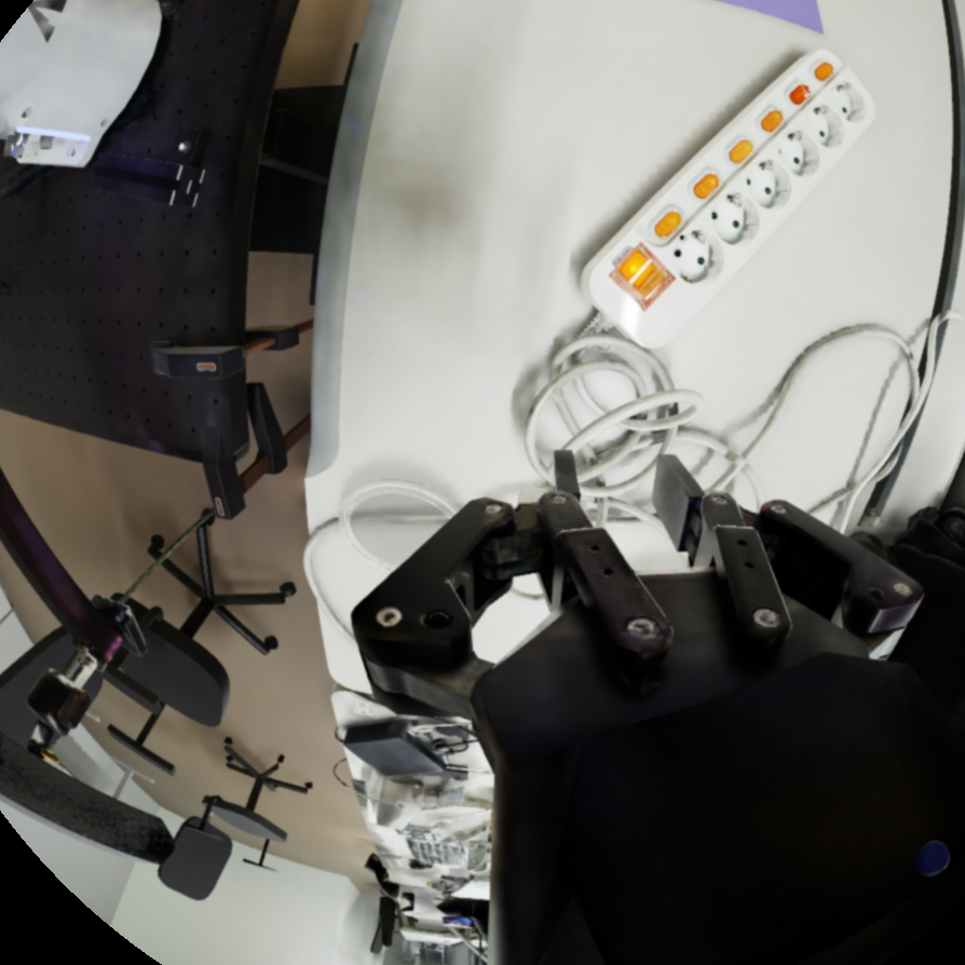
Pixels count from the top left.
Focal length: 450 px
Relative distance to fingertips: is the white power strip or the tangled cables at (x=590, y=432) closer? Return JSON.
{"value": "tangled cables"}
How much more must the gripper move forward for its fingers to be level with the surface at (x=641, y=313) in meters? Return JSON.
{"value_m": 0.143}
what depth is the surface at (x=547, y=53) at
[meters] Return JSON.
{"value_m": 0.252}
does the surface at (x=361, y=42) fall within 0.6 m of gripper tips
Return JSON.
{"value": true}
